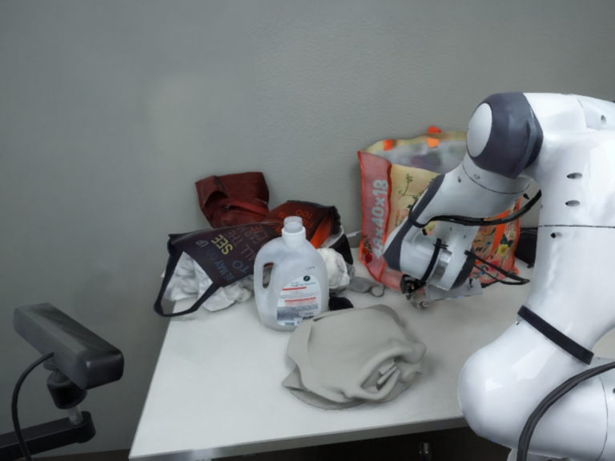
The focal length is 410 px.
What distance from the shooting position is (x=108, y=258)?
4.713 feet

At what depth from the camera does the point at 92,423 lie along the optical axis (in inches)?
17.35

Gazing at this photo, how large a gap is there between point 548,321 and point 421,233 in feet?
1.49

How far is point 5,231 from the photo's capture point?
136.4 cm

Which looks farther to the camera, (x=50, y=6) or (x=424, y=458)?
(x=50, y=6)

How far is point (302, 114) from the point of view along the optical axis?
1.29m

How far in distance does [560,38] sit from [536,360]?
1246 millimetres

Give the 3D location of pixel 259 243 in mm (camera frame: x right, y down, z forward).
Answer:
(-131, 36, 1113)

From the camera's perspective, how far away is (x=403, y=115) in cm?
132.3

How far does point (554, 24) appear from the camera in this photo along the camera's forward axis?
1.25m

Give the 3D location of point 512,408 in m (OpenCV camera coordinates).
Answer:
(0.208, 0.181, 0.420)

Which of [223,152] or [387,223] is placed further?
[223,152]

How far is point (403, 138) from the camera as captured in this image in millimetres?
1354

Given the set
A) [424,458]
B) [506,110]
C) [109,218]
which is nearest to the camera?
[506,110]

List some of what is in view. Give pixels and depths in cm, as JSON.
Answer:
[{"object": "white detergent jug", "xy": [291, 258], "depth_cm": 100.6}, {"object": "grey sock", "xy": [363, 285], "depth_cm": 124.2}, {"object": "dark red bag", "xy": [249, 193], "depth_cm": 128.0}, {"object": "grey cloth", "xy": [325, 353], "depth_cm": 92.3}]

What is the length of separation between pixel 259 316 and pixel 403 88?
82.1cm

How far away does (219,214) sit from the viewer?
1.25 metres

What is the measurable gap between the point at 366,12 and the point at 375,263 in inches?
29.46
